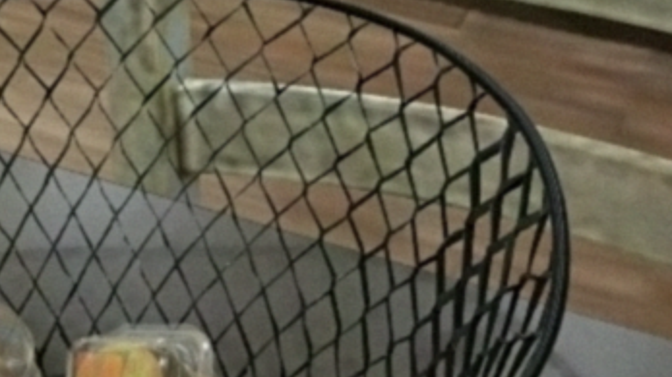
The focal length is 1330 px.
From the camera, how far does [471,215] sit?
0.809ft

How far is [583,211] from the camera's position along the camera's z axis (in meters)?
0.573

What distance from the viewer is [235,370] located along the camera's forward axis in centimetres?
33.6

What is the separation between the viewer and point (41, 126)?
2.021 metres

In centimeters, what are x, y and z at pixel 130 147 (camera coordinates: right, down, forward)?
(-9.1, -1.8, 58.3)

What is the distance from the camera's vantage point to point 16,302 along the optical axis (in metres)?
0.349

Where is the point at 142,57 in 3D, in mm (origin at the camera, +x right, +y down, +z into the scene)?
(-82, -56, 559)

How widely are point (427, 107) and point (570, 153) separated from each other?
0.063 metres

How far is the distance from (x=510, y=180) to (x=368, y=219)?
1669 millimetres

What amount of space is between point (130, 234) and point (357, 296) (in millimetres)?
67

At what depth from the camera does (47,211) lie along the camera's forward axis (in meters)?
0.381

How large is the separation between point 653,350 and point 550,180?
0.153m

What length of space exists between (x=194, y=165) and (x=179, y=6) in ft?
0.247

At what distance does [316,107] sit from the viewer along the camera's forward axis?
1.900ft

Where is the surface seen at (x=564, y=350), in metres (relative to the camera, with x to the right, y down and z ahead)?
(0.059, 0.042, 0.354)

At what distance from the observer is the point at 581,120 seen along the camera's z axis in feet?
7.084

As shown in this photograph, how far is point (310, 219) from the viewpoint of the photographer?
189.1 centimetres
